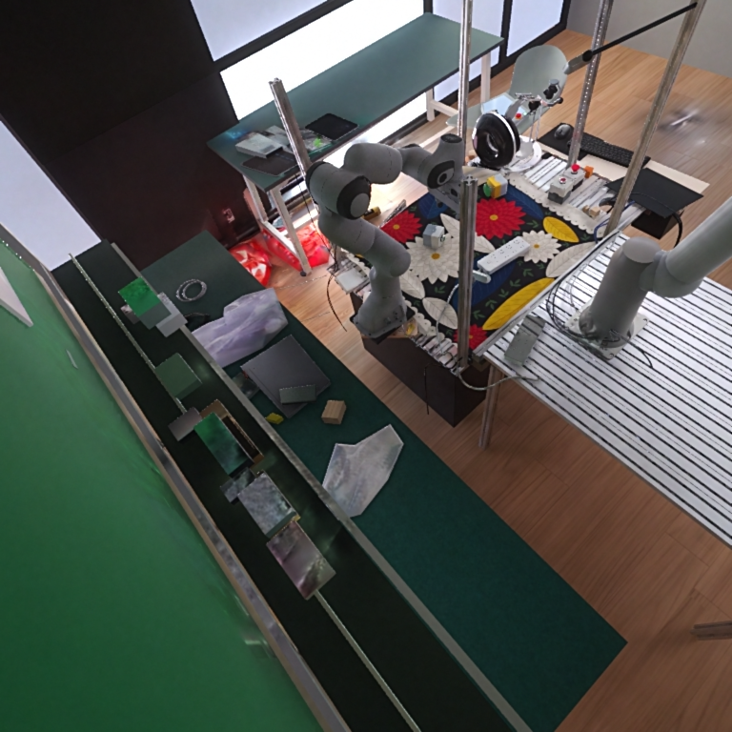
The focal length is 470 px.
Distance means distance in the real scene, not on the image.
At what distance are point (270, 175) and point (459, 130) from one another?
100.3 cm

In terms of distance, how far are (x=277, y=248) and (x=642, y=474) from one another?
2630mm

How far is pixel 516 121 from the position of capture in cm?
296.7

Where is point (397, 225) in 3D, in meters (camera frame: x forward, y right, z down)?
(2.175, 0.148, -0.650)

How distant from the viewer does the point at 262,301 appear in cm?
200.9

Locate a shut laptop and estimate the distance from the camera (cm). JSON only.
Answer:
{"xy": [298, 368], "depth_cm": 181.0}

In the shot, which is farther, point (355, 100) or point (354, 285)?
point (355, 100)

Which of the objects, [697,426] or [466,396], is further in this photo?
[466,396]

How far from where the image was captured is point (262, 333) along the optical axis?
6.293 ft

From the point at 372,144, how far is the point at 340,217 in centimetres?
21.3

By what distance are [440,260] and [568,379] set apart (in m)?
0.762

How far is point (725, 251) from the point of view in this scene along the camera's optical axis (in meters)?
1.126

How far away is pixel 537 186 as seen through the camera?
2.180m

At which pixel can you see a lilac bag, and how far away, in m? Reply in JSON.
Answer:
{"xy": [249, 327], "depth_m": 1.934}

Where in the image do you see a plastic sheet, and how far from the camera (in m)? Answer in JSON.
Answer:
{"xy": [344, 484], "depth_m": 1.545}

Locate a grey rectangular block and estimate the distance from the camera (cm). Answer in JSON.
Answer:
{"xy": [525, 340], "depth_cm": 164.8}

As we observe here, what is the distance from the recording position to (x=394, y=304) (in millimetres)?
1775

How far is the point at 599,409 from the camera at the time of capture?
4.977ft

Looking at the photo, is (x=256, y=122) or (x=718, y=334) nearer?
(x=718, y=334)

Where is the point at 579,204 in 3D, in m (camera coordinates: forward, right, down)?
(2.092, 0.947, -0.718)

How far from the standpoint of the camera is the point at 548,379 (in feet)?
5.207
